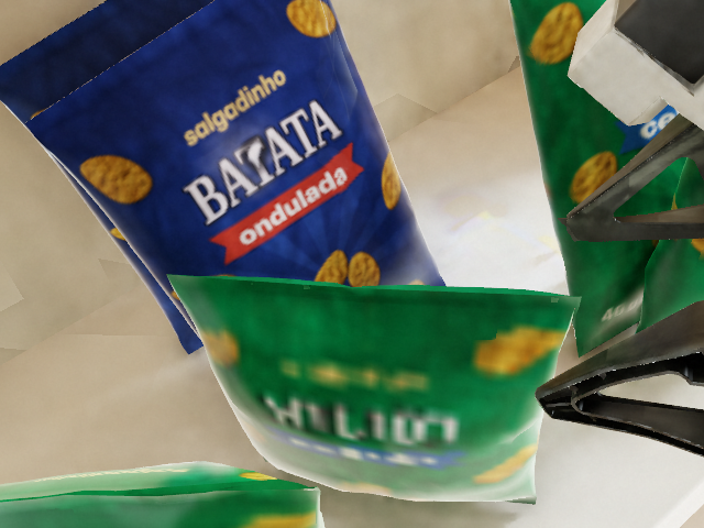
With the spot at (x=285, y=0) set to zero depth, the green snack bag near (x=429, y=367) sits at -12.6 centimeters.
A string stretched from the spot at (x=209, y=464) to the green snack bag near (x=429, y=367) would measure 8.9 centimeters.
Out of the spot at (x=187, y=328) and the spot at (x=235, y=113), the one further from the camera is the spot at (x=187, y=328).
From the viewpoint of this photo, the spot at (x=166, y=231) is 41.6 centimeters away.
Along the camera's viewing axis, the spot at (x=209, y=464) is 29.7 centimeters out.
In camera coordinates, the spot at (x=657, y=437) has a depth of 26.8 centimeters.
